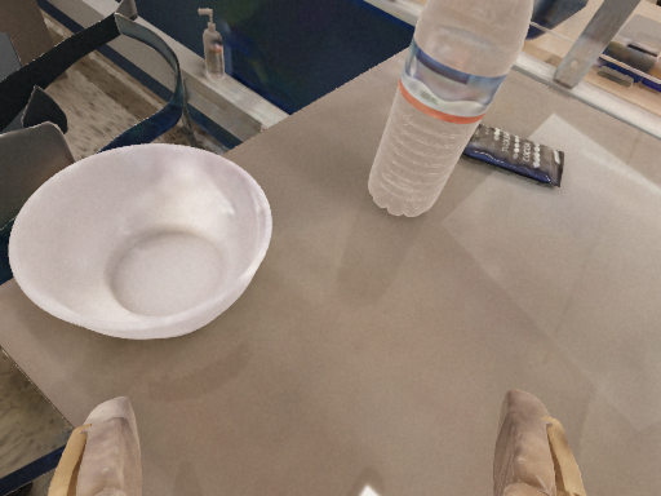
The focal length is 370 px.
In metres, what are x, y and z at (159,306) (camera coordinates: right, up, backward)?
(-0.106, -0.036, -0.230)

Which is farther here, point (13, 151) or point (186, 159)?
point (13, 151)

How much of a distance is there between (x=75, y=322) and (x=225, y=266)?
97 mm

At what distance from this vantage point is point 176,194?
0.848 ft

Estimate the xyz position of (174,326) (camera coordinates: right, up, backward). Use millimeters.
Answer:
(-75, -38, -178)

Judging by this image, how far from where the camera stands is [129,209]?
0.819 ft

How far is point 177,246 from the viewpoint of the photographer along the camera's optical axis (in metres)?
0.26

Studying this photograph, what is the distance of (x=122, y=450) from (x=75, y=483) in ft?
0.04

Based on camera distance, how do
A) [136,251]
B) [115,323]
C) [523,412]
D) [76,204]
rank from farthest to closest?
[136,251], [76,204], [115,323], [523,412]

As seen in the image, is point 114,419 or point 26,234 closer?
point 114,419

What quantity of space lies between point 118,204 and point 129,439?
0.570ft

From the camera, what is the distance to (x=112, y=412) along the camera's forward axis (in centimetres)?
11.9

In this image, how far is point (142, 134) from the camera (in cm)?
40.0

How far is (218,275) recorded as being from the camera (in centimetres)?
25.0

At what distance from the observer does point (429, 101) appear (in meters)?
0.23

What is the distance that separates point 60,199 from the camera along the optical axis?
214 mm

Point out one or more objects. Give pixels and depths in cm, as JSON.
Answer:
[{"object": "pump bottle", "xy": [214, 65], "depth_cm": 111.8}, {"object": "white bowl", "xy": [118, 209], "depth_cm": 24.6}, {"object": "black wrapped snack bar", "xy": [501, 144], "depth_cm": 38.8}, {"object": "water bottle", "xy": [491, 39], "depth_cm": 19.9}]

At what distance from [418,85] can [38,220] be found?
0.23 m
